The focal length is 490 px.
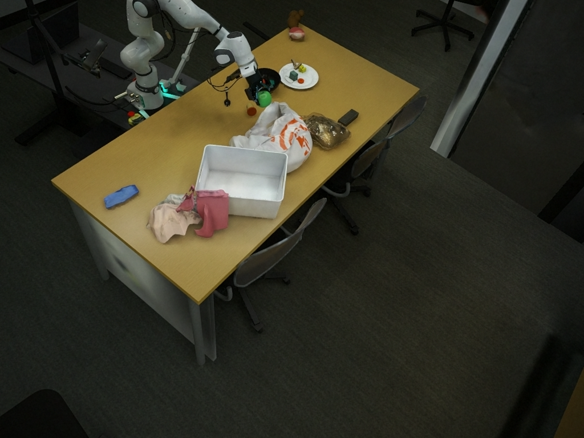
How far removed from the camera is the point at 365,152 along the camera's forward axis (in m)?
2.505

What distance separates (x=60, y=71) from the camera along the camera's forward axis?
9.298 feet

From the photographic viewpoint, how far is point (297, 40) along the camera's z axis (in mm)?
3013

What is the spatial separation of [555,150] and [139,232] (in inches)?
103.00

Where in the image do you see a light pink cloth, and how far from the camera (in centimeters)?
(158,220), 207.2 centimeters

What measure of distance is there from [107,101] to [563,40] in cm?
256.5

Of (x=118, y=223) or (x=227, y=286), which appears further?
(x=227, y=286)

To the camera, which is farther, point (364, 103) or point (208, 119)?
point (364, 103)

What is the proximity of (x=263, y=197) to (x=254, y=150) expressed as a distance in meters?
0.221

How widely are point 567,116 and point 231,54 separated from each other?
2.089 metres

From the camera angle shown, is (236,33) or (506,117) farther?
(506,117)

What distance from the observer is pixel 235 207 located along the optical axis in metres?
2.127

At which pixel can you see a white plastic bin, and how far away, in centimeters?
(259, 178), 233.0 centimeters

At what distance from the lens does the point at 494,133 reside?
3375 millimetres

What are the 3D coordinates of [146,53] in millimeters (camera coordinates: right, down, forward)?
(-718, -819, 2425)

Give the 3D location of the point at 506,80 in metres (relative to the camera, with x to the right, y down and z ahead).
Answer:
(1.356, -0.874, 3.099)

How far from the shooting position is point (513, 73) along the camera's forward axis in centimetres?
304.2

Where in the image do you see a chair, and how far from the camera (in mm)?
(343, 179), 2841 mm

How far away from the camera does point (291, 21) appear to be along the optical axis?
9.950 ft

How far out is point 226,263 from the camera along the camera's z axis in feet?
6.707

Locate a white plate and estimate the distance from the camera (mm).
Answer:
[307, 75], 2819 mm
